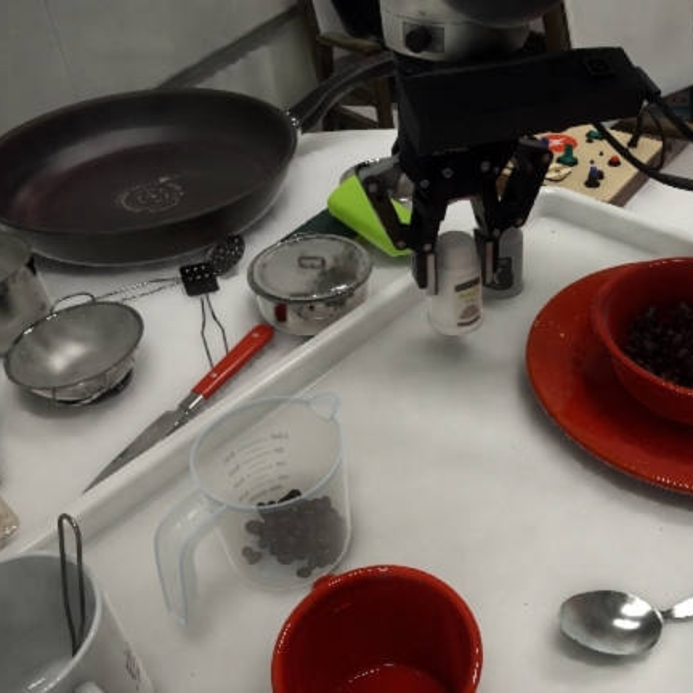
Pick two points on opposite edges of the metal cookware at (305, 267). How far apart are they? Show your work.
True size ≈ 9.6 cm
Endpoints: (253, 267), (368, 267)
Apparent size = 368 - 253 = 115 px
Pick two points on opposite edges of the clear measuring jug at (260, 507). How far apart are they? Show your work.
True size ≈ 9.9 cm
Endpoints: (162, 518), (348, 499)
Apparent size = √((348 - 162)² + (518 - 499)²) = 187 px
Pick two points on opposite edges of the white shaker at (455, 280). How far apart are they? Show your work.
True size ≈ 7.8 cm
Endpoints: (455, 231), (455, 335)
Apparent size = 335 - 231 = 104 px
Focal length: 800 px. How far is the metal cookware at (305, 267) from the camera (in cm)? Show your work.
Depth = focal length · true size / apparent size = 800 · 9.6 / 115 = 66.8 cm
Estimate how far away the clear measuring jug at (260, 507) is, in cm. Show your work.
Depth = focal length · true size / apparent size = 800 · 9.9 / 187 = 42.4 cm
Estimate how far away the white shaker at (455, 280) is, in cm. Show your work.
Depth = focal length · true size / apparent size = 800 · 7.8 / 104 = 60.0 cm
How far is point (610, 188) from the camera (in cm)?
77.9
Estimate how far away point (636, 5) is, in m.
1.534
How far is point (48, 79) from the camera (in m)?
1.278
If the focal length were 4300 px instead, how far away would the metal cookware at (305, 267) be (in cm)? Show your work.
Depth = focal length · true size / apparent size = 4300 · 9.6 / 115 = 359.0 cm
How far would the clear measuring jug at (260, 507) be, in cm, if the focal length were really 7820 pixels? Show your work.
Depth = focal length · true size / apparent size = 7820 · 9.9 / 187 = 414.0 cm
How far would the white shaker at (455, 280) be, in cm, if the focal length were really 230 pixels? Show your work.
Depth = focal length · true size / apparent size = 230 · 7.8 / 104 = 17.2 cm
